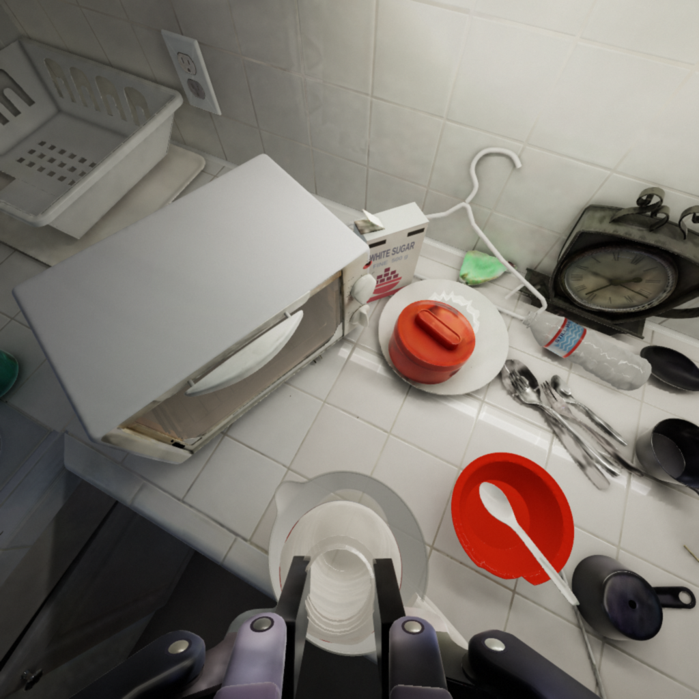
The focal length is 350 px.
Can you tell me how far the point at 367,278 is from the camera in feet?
1.469

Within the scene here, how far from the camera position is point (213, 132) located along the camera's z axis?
27.49 inches

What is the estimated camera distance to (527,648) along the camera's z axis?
81 mm

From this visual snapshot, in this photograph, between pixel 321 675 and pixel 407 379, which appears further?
pixel 321 675

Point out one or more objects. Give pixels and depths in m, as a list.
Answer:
- white dish rack (41, 121): 0.779 m
- toaster oven (188, 323): 0.366 m
- black measuring scoop (607, 600): 0.404 m

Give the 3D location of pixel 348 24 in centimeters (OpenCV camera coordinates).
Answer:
(-0.1, -40.7, 43.1)

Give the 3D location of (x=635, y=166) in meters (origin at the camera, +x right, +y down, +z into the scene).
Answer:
(0.345, -0.221, 0.417)

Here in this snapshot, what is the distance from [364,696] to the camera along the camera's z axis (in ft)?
3.583

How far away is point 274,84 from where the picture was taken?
54.8 cm

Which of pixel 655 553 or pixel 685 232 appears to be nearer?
pixel 685 232

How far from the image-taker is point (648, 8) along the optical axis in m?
0.313

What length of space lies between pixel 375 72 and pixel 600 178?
0.327 meters

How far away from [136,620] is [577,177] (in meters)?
1.397

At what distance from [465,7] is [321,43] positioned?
195 millimetres

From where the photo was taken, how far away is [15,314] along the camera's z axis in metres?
0.605

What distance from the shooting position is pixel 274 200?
44.1 cm

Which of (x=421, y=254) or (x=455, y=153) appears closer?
(x=455, y=153)

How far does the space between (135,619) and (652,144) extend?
144.4 centimetres
